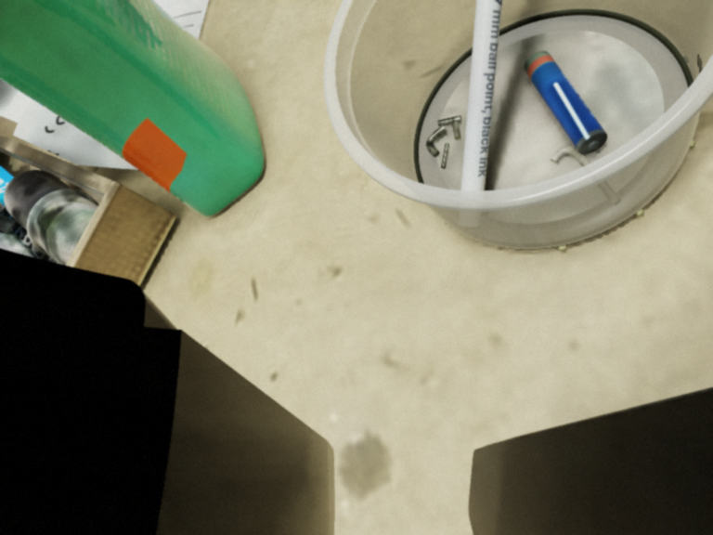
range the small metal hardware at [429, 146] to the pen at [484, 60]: 4.6 centimetres
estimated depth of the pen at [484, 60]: 18.2 centimetres
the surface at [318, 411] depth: 21.2 centimetres
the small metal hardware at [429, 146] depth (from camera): 22.1 centimetres
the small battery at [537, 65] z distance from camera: 20.3 centimetres
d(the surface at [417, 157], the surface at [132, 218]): 13.6 centimetres
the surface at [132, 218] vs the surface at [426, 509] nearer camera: The surface at [426, 509]
